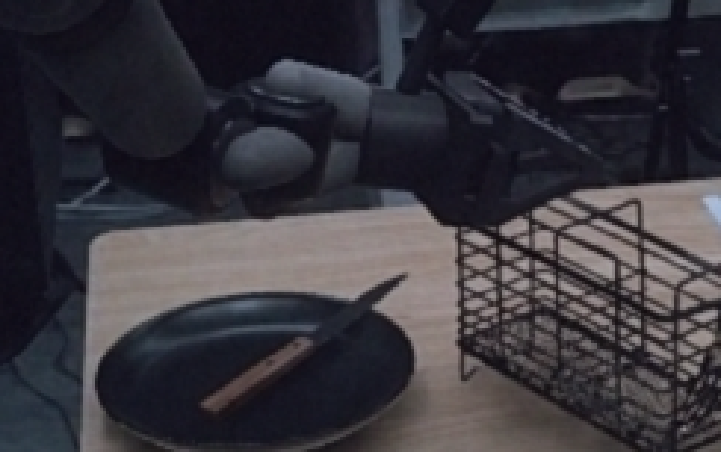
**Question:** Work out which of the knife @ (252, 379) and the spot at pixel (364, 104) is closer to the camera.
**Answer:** spot at pixel (364, 104)

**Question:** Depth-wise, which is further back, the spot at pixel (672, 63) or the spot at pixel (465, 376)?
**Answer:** spot at pixel (672, 63)

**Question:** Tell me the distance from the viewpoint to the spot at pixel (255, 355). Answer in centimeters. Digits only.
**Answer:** 136

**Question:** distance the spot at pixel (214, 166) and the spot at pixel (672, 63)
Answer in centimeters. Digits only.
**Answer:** 132

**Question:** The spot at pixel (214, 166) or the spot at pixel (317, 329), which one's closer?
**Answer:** spot at pixel (214, 166)

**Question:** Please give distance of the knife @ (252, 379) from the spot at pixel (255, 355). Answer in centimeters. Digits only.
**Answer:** 6

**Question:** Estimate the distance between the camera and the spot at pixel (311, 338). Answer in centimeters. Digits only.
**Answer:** 134

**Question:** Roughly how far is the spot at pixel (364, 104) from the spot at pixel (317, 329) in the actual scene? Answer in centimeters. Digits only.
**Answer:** 34

